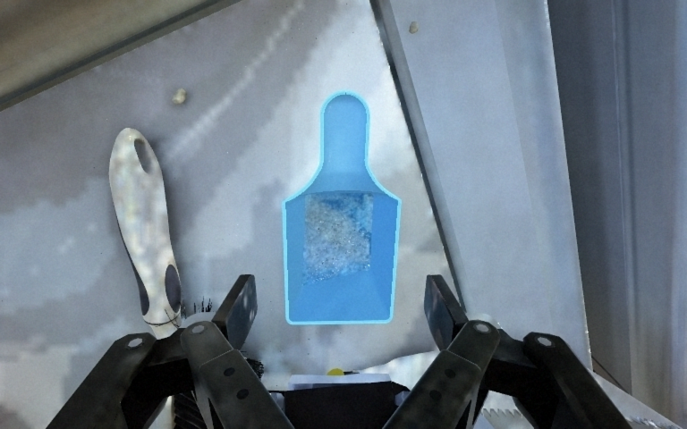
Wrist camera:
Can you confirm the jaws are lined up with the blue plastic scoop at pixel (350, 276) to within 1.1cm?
nope
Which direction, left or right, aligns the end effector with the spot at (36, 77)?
Left, no doubt.
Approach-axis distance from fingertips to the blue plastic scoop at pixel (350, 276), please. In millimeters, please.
About 38mm, forward only.
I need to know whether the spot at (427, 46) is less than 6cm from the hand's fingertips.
nope
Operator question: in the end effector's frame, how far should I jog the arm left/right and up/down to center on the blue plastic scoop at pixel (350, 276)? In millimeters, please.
Go 6mm right and 23mm down.
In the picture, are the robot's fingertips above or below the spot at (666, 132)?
In the picture, the robot's fingertips are below the spot at (666, 132).
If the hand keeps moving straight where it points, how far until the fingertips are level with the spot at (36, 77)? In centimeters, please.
5.2cm along the approach axis.
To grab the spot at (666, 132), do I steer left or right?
Right, I think.
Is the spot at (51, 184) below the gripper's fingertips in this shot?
Nope.
